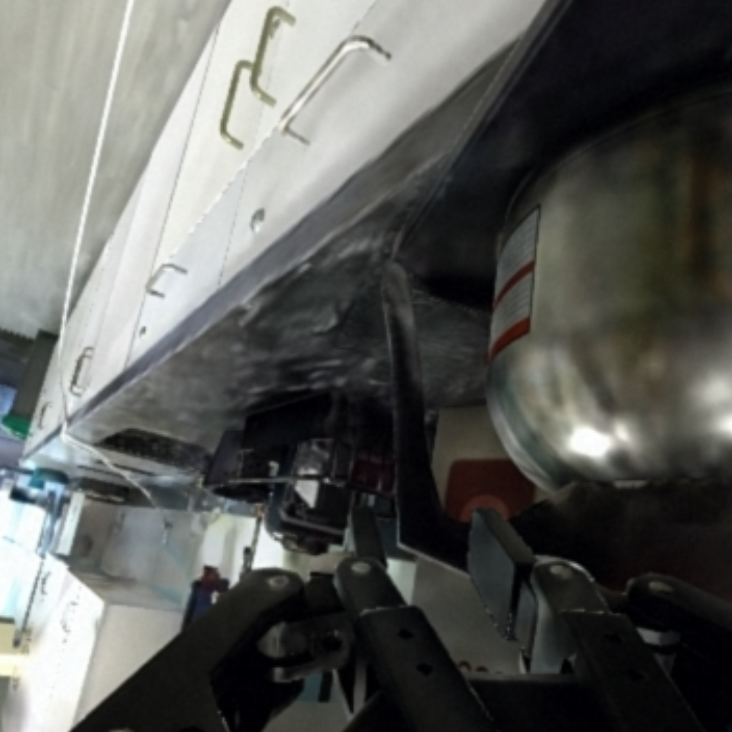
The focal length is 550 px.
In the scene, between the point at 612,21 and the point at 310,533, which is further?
the point at 310,533

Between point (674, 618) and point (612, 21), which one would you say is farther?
point (612, 21)

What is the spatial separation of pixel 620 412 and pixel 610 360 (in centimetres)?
1.7

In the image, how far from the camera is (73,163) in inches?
68.02

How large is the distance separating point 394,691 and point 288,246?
0.353 m

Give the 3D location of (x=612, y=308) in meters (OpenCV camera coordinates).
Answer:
(0.072, -0.014, 0.184)

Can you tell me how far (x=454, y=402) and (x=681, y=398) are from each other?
1.393ft

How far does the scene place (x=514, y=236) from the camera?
24.3cm

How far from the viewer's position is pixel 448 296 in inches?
13.16

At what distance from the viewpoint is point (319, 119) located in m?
0.460

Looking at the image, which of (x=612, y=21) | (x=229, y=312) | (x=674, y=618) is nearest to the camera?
(x=674, y=618)

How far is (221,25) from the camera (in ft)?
3.602

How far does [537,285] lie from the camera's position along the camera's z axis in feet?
0.704

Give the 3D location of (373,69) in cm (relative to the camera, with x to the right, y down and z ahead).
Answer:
(-0.5, -18.9, 40.1)

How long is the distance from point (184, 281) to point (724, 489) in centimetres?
63.8

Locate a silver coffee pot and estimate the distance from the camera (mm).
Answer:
(693, 358), 169 mm

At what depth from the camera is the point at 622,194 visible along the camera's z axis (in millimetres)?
198

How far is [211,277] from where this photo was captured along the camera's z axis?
0.585 meters
